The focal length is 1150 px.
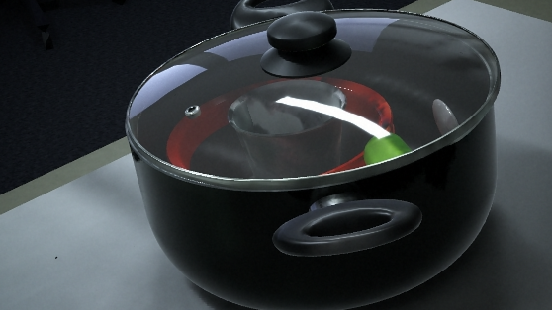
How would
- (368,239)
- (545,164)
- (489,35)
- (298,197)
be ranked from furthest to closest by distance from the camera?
(489,35)
(545,164)
(298,197)
(368,239)

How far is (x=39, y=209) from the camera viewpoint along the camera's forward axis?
0.899 meters

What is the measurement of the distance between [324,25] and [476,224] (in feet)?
0.522

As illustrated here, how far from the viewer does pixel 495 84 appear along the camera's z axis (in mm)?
716

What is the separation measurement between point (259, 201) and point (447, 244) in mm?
126

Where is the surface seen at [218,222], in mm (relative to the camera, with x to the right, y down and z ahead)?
(-35, 40, 685)

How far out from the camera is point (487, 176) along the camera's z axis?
72.7 centimetres

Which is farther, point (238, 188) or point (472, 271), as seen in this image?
point (472, 271)

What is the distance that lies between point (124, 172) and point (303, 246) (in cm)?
36.2

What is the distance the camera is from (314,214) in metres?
0.628

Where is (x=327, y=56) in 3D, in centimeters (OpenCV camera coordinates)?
(3.3, -6.3, 73.0)

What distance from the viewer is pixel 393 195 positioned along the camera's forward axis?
0.668 metres

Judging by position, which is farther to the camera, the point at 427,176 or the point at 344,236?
the point at 427,176

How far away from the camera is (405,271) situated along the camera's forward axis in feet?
2.291

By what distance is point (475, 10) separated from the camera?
1106 millimetres

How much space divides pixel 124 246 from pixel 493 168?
0.274 meters

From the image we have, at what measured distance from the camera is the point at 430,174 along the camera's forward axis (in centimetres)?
67.6
